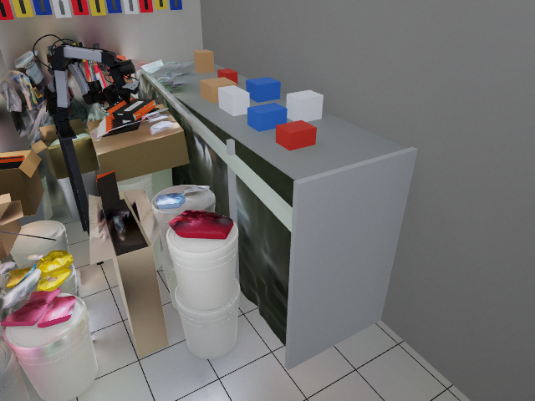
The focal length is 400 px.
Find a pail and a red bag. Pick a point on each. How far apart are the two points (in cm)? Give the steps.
Pail: pixel (211, 266), depth ≈ 174.6 cm
Red bag: pixel (182, 223), depth ≈ 181.8 cm
Difference across the image ≈ 22.8 cm
Depth difference = 181.8 − 174.6 = 7.2 cm
Distance = √(difference across the image² + depth difference²) = √(22.8² + 7.2²) = 23.9 cm
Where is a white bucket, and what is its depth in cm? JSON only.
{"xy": [73, 361], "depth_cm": 178.5}
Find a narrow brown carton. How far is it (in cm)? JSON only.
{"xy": [143, 316], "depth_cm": 196.5}
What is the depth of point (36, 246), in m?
2.302
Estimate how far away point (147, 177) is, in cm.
233.4
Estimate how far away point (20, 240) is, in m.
2.348
